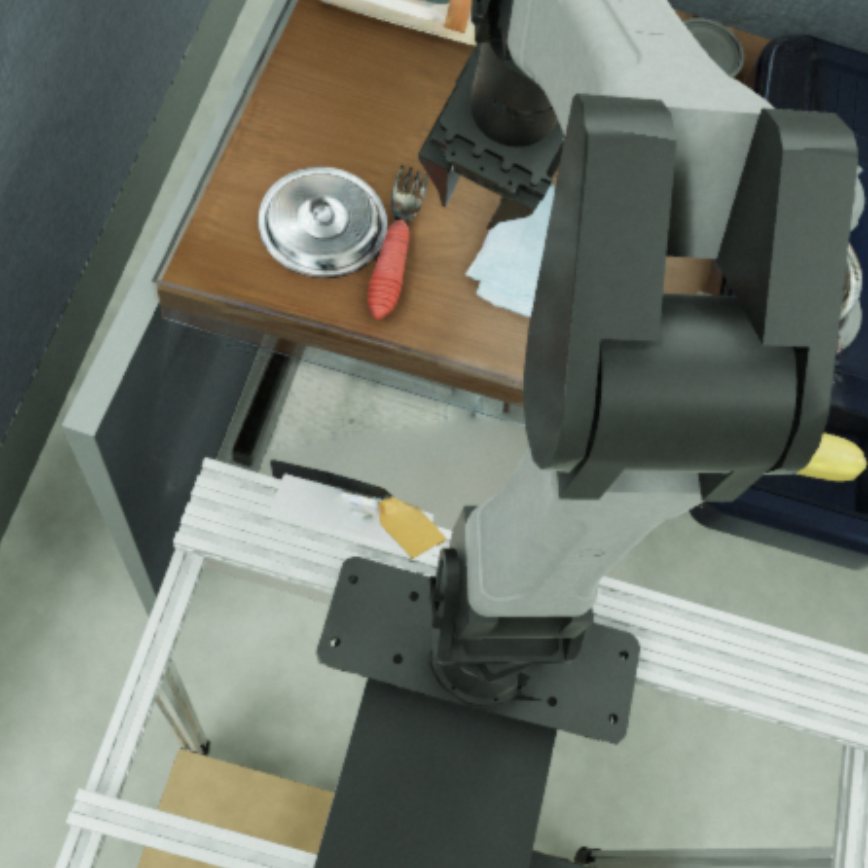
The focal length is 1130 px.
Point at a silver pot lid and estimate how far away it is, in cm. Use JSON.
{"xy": [310, 207], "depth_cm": 85.0}
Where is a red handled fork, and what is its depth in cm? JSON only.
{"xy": [394, 242], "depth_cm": 83.3}
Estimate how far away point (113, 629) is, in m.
1.39
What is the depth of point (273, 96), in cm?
89.0
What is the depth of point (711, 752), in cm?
144.9
